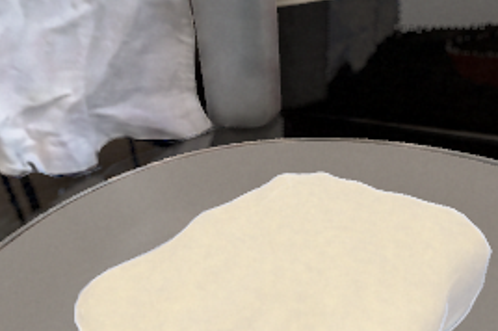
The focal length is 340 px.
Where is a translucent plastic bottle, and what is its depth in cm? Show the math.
Position in the image: (249, 79)
Edge pixels: (195, 20), (276, 15)
Apparent size = sqrt((276 - 195)^2 + (20 - 15)^2) = 81 px
Actual size ≈ 7.1 cm
Distance from the camera = focal length * actual size / apparent size = 340 * 7.1 / 81 = 29.8 cm
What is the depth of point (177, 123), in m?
0.306
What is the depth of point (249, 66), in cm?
28.8
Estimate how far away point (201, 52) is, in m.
0.305
